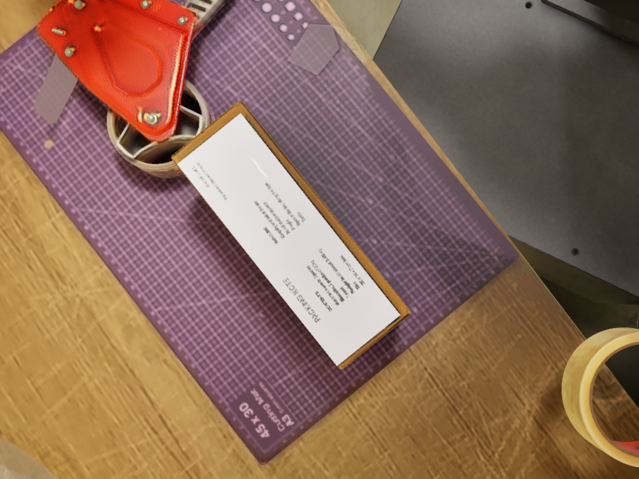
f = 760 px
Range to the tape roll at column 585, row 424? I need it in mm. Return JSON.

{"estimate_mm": 526}

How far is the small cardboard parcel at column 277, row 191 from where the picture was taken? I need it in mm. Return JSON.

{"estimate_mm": 563}

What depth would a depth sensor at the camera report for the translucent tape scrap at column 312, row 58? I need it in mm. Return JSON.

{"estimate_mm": 705}

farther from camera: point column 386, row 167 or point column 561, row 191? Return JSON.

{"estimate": "point column 561, row 191"}

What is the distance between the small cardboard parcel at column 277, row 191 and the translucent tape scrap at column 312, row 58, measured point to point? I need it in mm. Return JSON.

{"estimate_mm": 195}

